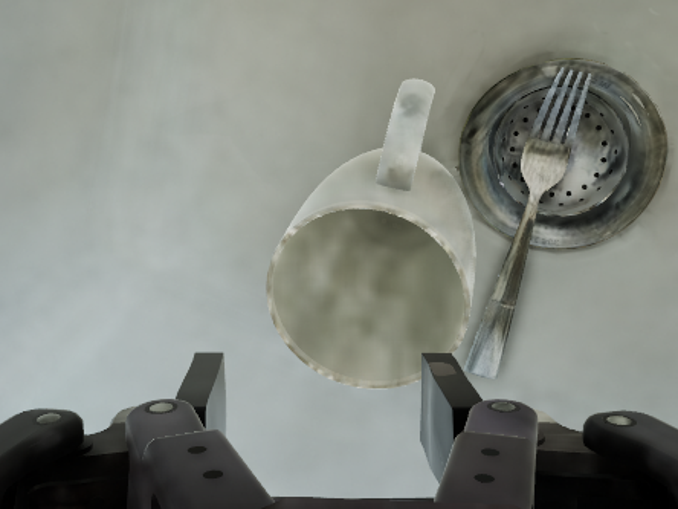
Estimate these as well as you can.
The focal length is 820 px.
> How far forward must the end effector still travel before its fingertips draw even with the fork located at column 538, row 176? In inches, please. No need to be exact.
12 inches.
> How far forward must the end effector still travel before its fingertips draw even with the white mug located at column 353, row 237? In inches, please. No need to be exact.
12 inches.
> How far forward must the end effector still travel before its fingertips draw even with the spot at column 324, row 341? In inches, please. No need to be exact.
9 inches.
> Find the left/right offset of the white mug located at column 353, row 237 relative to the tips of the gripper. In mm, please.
Right 28 millimeters.
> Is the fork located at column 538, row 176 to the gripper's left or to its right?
Right.
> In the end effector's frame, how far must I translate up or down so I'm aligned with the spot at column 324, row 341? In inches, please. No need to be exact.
Move the gripper 2 inches down.
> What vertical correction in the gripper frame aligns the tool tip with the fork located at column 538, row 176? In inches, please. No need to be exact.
Up 1 inch.
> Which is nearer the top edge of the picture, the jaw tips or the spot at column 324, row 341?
The spot at column 324, row 341 is nearer the top of the picture than the jaw tips.
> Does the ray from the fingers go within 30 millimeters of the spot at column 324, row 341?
No.
